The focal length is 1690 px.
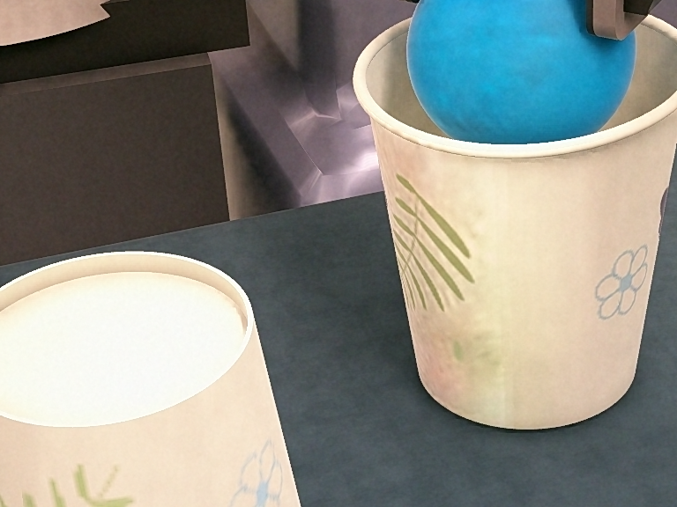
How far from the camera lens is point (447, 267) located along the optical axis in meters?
0.37

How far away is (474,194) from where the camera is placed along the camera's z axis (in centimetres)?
35.5

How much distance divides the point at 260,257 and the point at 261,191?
0.20 meters

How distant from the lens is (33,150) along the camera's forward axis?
1.909ft

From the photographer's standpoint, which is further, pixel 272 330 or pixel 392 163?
pixel 272 330

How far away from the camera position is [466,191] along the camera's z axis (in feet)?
1.17

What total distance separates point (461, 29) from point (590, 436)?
10.2 cm

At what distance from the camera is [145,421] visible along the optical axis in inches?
10.95

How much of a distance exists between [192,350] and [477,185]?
3.26 inches

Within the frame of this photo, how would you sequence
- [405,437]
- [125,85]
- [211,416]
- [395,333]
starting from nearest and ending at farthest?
[211,416] < [405,437] < [395,333] < [125,85]

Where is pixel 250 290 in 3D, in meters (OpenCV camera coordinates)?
(-0.024, 0.010, 0.455)

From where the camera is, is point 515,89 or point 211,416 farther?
point 515,89

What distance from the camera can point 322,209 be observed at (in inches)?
19.23

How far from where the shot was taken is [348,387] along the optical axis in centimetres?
41.5

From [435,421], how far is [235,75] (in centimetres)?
32.8

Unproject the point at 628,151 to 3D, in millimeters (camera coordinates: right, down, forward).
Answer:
(61, -21, 355)

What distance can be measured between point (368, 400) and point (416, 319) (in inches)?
1.07

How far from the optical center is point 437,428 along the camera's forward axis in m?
0.40

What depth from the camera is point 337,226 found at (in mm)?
480

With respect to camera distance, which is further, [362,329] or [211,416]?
[362,329]

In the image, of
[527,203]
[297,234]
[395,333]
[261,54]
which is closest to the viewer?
[527,203]

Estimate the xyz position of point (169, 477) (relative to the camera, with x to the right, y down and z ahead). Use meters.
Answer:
(-0.028, 0.038, 0.284)

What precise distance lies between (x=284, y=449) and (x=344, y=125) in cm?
33.1
